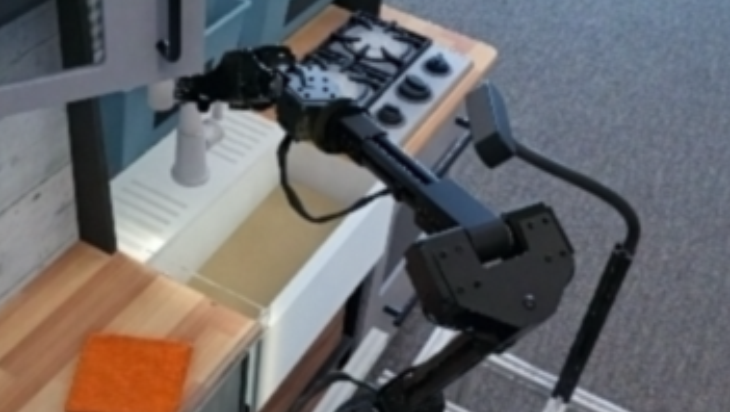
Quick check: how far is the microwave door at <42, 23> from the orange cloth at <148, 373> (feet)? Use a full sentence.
The distance from the microwave door at <42, 23> to the orange cloth at <148, 373> is 1.4 feet.
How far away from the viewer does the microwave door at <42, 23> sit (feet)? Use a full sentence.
Measured from the camera, the microwave door at <42, 23> is 2.3 feet away.
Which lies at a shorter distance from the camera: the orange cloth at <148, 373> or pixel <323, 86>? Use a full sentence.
Between the orange cloth at <148, 373> and pixel <323, 86>, the one more in the foreground is pixel <323, 86>.
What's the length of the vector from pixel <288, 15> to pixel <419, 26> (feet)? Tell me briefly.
Straight-line distance, pixel <288, 15> to pixel <419, 26>: 0.9 feet.
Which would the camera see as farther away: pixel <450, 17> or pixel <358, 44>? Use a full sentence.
Of pixel <450, 17> and pixel <358, 44>, the one farther from the camera is pixel <450, 17>.
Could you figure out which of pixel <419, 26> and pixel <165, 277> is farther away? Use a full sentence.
When pixel <419, 26> and pixel <165, 277> are compared by camera distance, the farther is pixel <419, 26>.
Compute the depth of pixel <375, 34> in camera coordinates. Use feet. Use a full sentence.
The z-distance from the camera to pixel <375, 34> is 4.9 feet.
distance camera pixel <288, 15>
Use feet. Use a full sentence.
Measured from the camera, pixel <288, 15> is 4.5 feet away.
